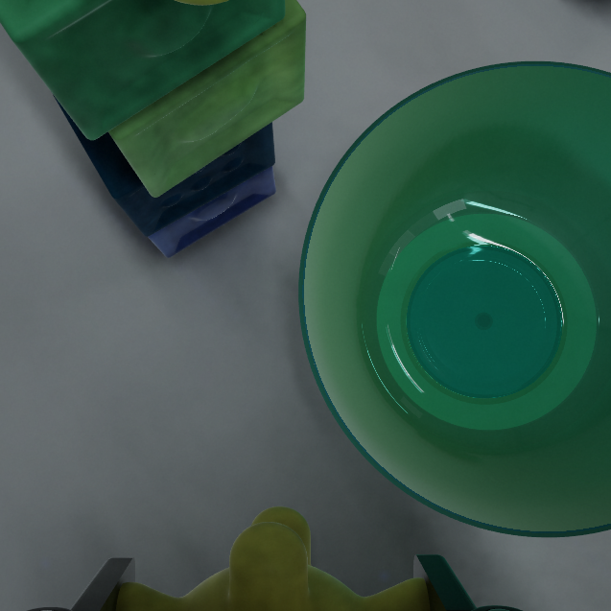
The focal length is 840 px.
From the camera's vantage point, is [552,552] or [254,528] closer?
[254,528]

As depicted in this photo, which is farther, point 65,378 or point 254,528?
point 65,378

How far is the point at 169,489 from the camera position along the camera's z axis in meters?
0.336

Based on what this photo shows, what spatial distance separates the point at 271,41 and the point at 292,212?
15.9cm

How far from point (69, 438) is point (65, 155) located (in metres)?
0.119

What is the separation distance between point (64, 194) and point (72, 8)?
0.224 meters

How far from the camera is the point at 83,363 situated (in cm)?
34.3

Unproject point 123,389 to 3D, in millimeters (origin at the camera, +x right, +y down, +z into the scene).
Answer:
(-75, 35, 341)

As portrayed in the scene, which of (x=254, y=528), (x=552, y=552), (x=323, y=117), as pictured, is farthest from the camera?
(x=323, y=117)

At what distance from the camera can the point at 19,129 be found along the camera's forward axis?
35.6 centimetres

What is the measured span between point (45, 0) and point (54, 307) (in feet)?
0.734

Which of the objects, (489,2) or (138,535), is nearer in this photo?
(138,535)

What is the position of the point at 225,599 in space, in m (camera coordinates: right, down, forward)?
(-0.015, 0.055, 0.157)

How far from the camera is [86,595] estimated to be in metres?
0.153

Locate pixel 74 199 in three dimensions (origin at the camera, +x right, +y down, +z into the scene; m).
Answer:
(-0.098, -0.045, 0.352)

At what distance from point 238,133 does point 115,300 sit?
132mm

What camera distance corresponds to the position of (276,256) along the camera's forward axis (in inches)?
13.74

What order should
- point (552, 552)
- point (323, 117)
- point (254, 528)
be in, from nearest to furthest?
point (254, 528) < point (552, 552) < point (323, 117)

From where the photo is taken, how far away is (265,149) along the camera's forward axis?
0.277 metres

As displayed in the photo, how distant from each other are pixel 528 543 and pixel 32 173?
0.255 meters

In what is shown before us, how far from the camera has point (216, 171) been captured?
27.9cm

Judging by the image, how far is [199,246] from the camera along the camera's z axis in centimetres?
34.9

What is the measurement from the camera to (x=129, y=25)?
0.513 ft
